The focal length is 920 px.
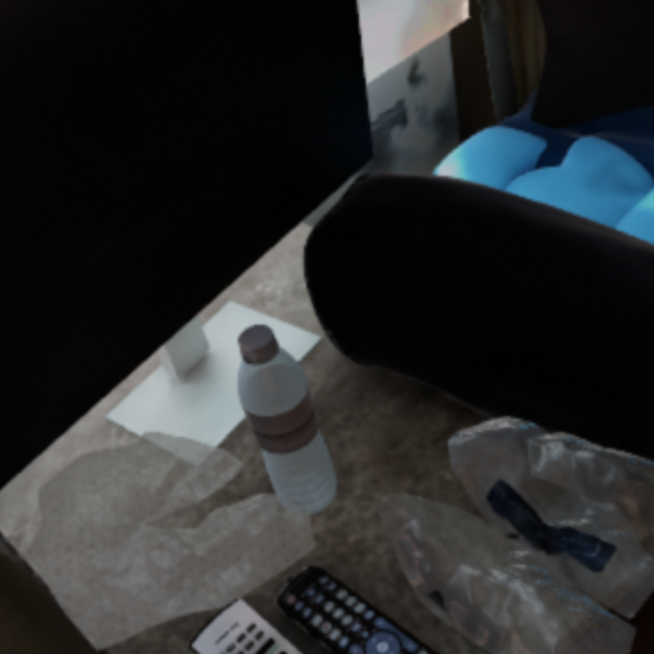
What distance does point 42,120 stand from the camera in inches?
25.63

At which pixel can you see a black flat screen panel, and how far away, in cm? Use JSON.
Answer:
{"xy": [184, 97], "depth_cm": 75.1}

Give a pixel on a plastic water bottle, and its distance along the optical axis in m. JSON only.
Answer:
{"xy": [282, 410], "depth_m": 0.700}

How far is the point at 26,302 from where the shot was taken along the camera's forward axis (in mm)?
698

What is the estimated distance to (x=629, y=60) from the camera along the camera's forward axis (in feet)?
3.778

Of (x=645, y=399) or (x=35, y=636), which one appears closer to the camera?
(x=35, y=636)

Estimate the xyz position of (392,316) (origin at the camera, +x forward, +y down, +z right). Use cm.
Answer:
(81.2, -0.8, 5.7)

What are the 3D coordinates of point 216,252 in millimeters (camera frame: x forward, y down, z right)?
(854, -68, -102)

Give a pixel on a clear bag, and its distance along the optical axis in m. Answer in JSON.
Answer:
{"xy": [444, 575], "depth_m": 0.696}

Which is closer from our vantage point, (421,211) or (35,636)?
(35,636)

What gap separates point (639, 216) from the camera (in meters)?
1.105

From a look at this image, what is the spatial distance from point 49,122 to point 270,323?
383 mm

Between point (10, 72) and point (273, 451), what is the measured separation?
335 millimetres

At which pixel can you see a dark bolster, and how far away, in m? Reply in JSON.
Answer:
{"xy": [497, 325], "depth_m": 0.758}

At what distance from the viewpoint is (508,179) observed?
1.220 m

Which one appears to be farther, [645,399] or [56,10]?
[645,399]

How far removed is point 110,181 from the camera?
721 mm

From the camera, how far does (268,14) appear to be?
0.795 meters

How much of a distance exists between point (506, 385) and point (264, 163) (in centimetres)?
30.3

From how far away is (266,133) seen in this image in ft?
2.785

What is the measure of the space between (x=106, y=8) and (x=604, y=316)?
427mm
